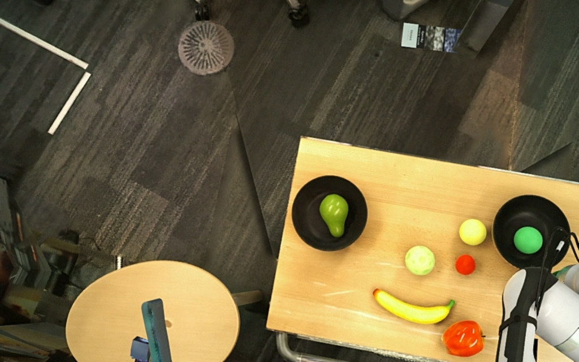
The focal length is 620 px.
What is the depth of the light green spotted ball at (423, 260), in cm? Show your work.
Actual size ≈ 6.4 cm
Endpoints: (405, 260), (434, 260)
Size in pixels = 434 − 405 = 29 px
Distance = focal length × actual size ÷ size in pixels = 620 × 6.4 ÷ 29 = 136.8 cm
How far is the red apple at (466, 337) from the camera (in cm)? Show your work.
Actual size ≈ 9.0 cm
Endpoints: (445, 348), (482, 330)
Size in pixels = √((482 − 445)² + (348 − 330)²) = 41 px
Distance = focal length × actual size ÷ size in pixels = 620 × 9.0 ÷ 41 = 136.1 cm
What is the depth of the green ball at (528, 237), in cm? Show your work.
Actual size ≈ 6.0 cm
Endpoints: (528, 226), (528, 253)
Size in pixels = 253 − 226 = 27 px
Distance = focal length × actual size ÷ size in pixels = 620 × 6.0 ÷ 27 = 137.8 cm
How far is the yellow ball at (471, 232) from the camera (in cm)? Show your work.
Actual size ≈ 5.8 cm
Endpoints: (463, 241), (482, 222)
Size in pixels = √((482 − 463)² + (241 − 222)²) = 27 px
Distance = focal length × actual size ÷ size in pixels = 620 × 5.8 ÷ 27 = 133.2 cm
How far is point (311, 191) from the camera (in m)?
1.429
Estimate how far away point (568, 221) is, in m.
1.429
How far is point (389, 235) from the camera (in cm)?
143.0
